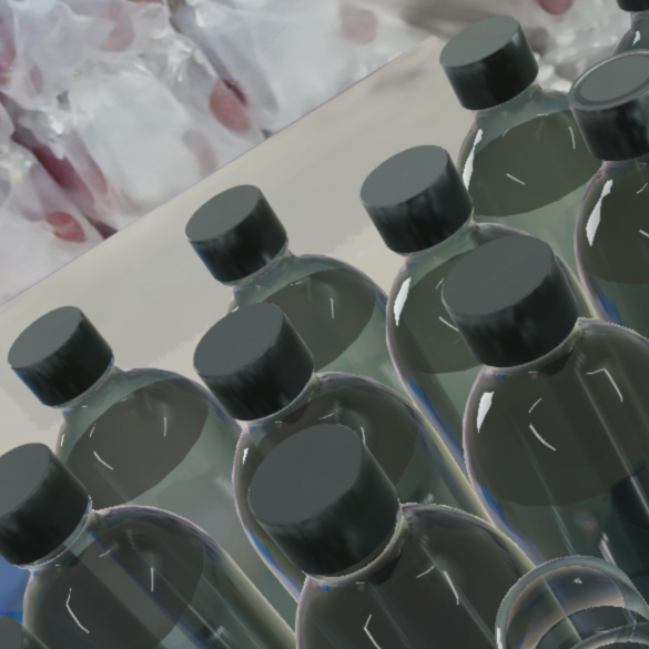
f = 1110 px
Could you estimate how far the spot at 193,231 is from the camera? 34.9 cm
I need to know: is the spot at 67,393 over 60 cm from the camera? nope
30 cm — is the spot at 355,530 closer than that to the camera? yep
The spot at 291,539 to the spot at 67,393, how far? 13.7 cm
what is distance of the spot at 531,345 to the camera 25.4 cm
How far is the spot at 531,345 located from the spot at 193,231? 13.4 cm
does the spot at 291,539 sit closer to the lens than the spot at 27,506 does yep
